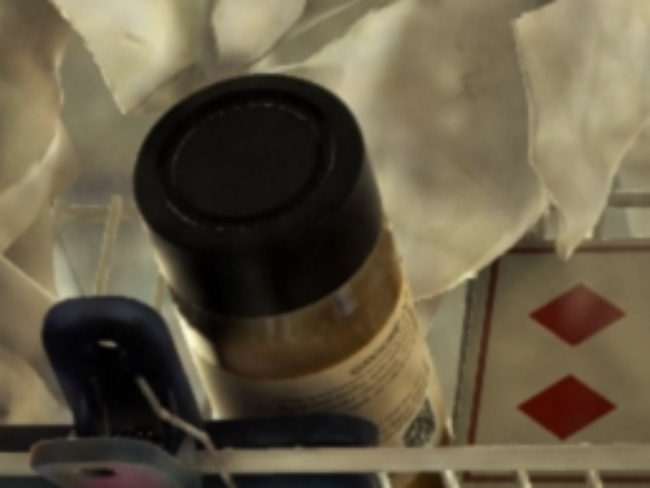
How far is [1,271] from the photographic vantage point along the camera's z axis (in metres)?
0.654

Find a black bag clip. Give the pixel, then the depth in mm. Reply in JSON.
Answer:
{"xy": [150, 408], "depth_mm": 603}

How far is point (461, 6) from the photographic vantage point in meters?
0.630

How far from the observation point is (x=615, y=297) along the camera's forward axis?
2.186 ft

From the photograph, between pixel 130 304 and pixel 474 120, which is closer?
pixel 130 304

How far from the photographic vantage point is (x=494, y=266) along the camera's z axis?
2.223ft

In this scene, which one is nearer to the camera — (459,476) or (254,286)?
(254,286)

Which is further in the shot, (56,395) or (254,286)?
(56,395)

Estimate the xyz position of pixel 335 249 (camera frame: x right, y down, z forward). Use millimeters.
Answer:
(2, 1, 592)

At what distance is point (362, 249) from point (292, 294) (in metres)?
0.016

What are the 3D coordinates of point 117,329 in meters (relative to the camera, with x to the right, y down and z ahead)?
(-0.037, 0.015, 0.586)

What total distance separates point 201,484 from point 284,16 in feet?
0.300

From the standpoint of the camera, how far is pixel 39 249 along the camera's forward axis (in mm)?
676

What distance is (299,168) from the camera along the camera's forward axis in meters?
0.594

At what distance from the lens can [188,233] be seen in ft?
1.930

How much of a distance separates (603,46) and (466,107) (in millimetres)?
41

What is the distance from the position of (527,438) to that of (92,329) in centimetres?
10.5

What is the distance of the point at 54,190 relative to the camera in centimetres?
63.2
